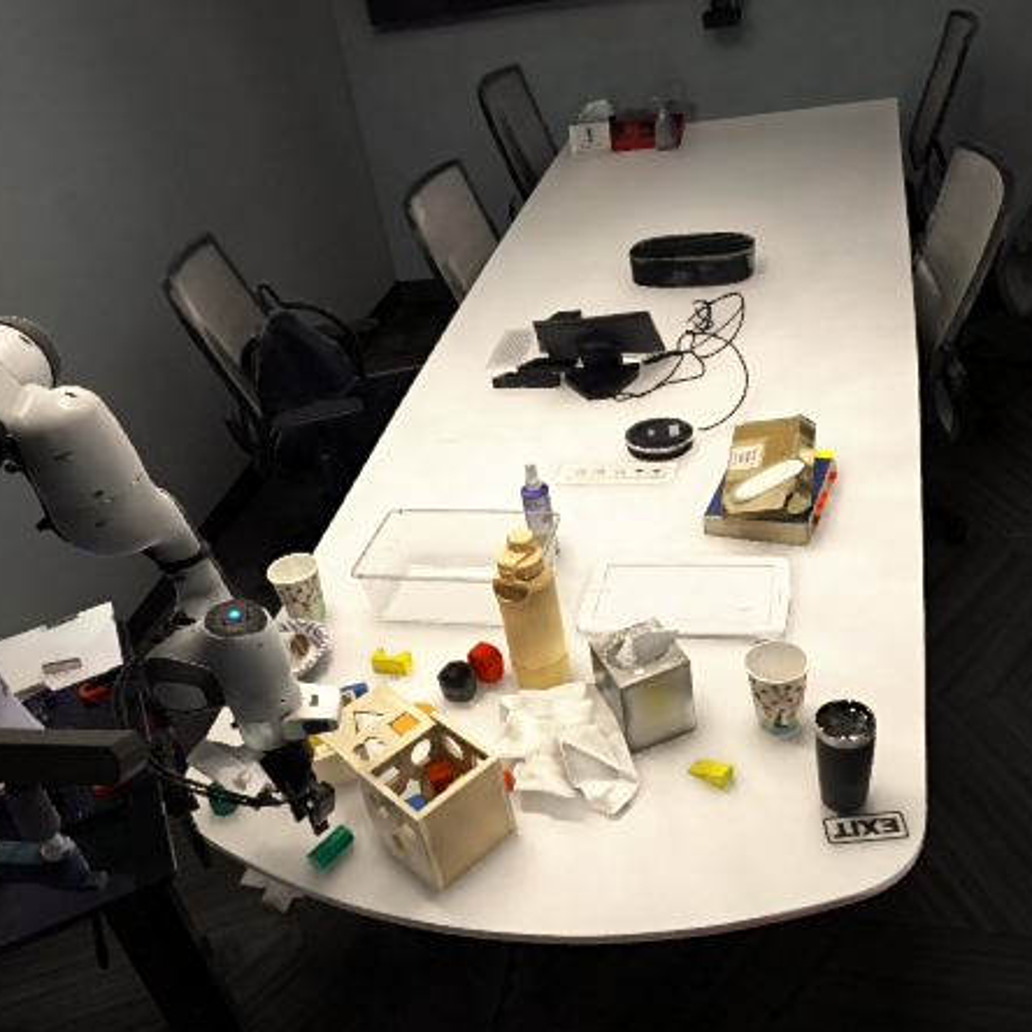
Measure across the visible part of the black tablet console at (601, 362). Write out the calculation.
Physical size ≈ 18.8 cm
Opposite edges: (597, 316), (605, 399)
Apparent size = sqrt((605 - 597)^2 + (399 - 316)^2) = 83 px
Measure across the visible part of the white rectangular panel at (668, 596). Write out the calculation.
Physical size ≈ 33.9 cm
Opposite edges: (583, 594), (789, 599)
Apparent size = sqrt((789 - 583)^2 + (599 - 594)^2) = 206 px
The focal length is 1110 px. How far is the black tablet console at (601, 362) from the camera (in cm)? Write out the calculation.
Depth = focal length * physical size / apparent size = 1110 * 18.8 / 83 = 251.4 cm
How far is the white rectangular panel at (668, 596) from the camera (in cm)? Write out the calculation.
Depth = focal length * physical size / apparent size = 1110 * 33.9 / 206 = 182.7 cm
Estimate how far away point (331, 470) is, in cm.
296.2
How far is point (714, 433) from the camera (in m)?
2.258
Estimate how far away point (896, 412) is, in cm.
220.2
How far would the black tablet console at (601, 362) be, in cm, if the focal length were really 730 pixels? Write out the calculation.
Depth = focal length * physical size / apparent size = 730 * 18.8 / 83 = 165.3 cm
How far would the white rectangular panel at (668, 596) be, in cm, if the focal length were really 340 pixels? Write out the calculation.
Depth = focal length * physical size / apparent size = 340 * 33.9 / 206 = 56.0 cm
